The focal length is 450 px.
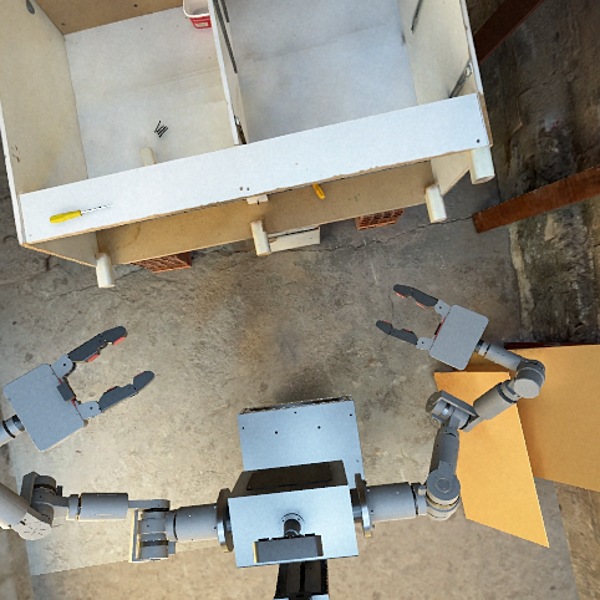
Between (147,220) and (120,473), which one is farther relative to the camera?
(120,473)

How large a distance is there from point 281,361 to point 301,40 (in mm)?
1458

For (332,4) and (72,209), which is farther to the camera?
(332,4)

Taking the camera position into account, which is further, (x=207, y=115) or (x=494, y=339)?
(x=494, y=339)

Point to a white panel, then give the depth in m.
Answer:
(445, 123), 1.202 m

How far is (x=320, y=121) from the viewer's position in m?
1.711

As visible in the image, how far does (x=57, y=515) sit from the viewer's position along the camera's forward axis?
1.138 meters

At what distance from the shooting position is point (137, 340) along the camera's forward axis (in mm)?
2424

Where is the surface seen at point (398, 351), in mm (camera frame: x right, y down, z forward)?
(512, 275, 2378)

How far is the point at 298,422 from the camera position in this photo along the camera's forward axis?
1.939 meters

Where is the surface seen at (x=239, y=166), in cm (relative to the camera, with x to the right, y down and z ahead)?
(-16.3, -35.2, 120.8)

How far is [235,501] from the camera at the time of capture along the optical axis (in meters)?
1.150

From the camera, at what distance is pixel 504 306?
7.793 feet

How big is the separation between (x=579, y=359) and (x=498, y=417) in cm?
45.1

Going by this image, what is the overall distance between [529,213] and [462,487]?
1358 millimetres

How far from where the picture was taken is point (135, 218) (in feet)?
3.955

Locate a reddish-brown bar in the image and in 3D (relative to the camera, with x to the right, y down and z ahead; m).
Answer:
(576,187), at (1.054, -0.425, 1.809)

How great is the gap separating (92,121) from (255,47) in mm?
684

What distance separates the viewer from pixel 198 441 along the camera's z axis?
93.68 inches
